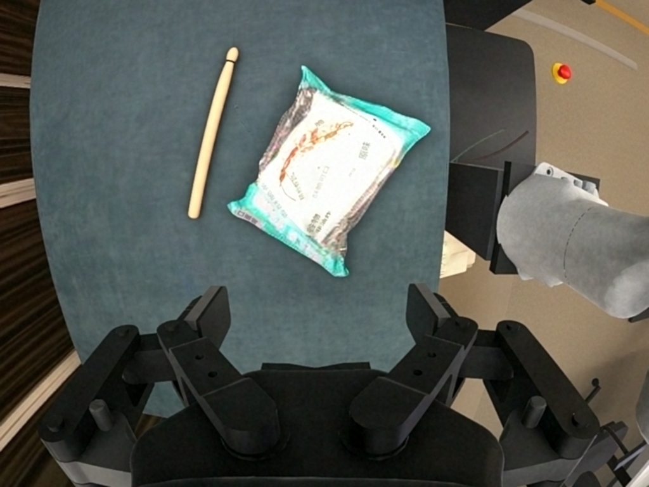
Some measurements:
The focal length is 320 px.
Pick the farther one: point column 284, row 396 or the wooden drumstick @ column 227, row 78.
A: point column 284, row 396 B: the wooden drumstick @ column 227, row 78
B

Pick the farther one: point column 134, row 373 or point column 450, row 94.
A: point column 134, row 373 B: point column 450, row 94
B

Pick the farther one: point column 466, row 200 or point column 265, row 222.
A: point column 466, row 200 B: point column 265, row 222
A

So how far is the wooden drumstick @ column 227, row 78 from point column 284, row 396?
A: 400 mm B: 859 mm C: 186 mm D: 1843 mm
A

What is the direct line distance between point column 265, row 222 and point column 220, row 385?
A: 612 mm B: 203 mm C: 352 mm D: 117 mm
C

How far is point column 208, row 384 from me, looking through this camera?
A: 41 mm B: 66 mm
B

